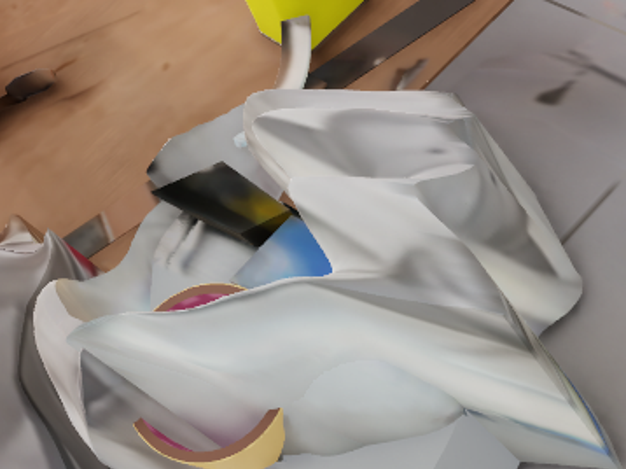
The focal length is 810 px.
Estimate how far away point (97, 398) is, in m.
0.368
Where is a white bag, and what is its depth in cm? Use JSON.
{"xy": [415, 256], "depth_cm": 32.6}
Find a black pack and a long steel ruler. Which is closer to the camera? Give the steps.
Black pack: pixel (236, 209), depth ≈ 44.7 cm
Long steel ruler: pixel (418, 18), depth ≈ 56.8 cm
Depths: 44.7 < 56.8
Closer to the camera: black pack
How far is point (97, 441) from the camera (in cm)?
39.0
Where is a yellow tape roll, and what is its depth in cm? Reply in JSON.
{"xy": [263, 454], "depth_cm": 37.8}
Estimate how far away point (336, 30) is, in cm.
58.8
